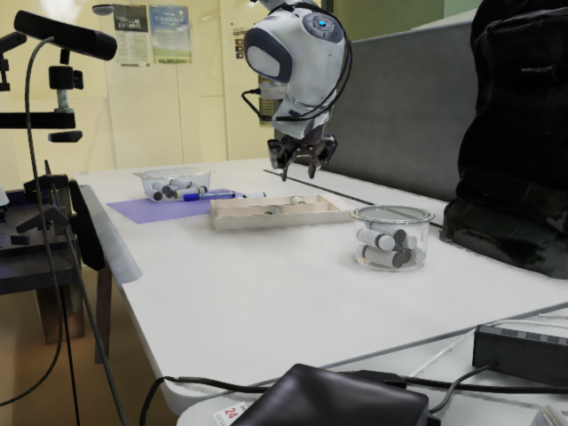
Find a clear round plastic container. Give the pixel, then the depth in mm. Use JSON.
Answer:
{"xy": [374, 242], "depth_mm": 770}

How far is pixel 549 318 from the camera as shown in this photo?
60.6cm

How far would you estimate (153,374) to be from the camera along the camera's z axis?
1.89 meters

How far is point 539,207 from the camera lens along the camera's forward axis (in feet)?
2.53

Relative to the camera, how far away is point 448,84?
1195 millimetres

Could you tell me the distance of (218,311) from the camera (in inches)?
25.32

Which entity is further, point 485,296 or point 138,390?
point 138,390

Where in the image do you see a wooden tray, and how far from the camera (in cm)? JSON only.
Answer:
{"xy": [237, 208], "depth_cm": 110.0}

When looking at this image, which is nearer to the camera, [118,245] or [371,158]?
[118,245]

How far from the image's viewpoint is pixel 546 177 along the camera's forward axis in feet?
2.56

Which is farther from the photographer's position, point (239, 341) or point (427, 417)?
point (239, 341)

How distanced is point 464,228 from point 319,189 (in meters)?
0.60

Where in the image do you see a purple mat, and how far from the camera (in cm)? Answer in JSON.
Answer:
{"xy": [161, 213], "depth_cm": 117.5}

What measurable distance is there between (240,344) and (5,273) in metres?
0.36

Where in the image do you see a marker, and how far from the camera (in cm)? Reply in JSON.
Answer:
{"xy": [208, 196], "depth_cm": 130.2}

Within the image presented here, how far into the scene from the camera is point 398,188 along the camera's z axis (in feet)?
4.63

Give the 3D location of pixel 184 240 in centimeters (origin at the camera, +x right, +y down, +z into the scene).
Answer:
(-18.2, 5.1, 95.8)

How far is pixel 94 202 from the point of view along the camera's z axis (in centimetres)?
134.2

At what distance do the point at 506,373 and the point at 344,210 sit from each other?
58.6 centimetres

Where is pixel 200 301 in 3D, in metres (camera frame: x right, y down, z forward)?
(-0.108, 0.114, 0.678)

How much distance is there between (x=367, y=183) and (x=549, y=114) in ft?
2.47
